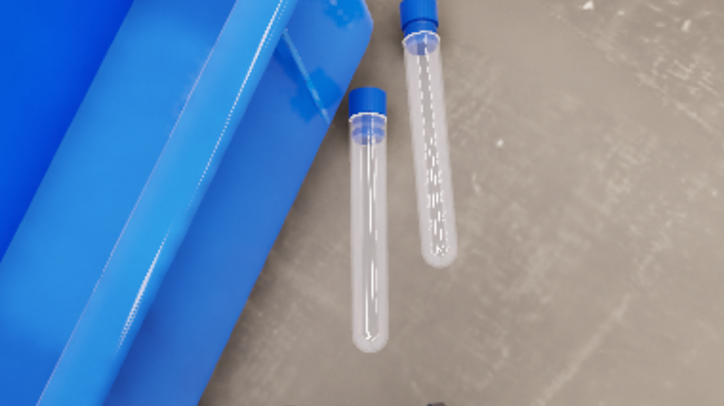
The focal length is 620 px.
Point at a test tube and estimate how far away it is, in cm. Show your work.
Location: (370, 142)
Opposite edges: (367, 112), (370, 352)
Span in the image = √((370 - 367)² + (352 - 112)²) = 240 px
Physical span ≈ 7.6 cm
Depth = focal length · physical span / span in the image = 620 · 7.6 / 240 = 19.6 cm
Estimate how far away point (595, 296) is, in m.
0.196
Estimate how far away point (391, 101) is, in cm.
21.3
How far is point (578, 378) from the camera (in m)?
0.194
